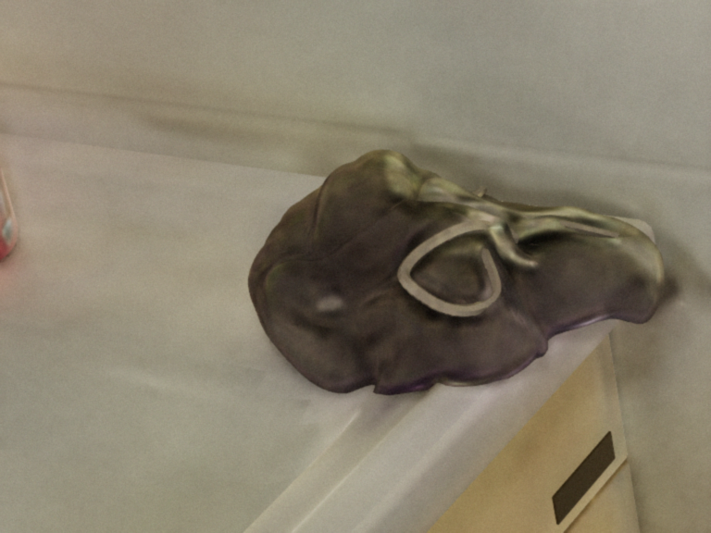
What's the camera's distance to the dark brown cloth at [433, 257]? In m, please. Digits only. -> 1.109
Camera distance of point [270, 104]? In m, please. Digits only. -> 1.285
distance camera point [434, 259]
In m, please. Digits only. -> 1.109
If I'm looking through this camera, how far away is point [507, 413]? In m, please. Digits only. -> 1.094
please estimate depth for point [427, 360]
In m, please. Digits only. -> 1.104
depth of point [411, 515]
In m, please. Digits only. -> 1.038
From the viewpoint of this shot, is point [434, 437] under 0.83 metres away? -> no
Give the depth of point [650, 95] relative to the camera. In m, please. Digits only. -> 1.147
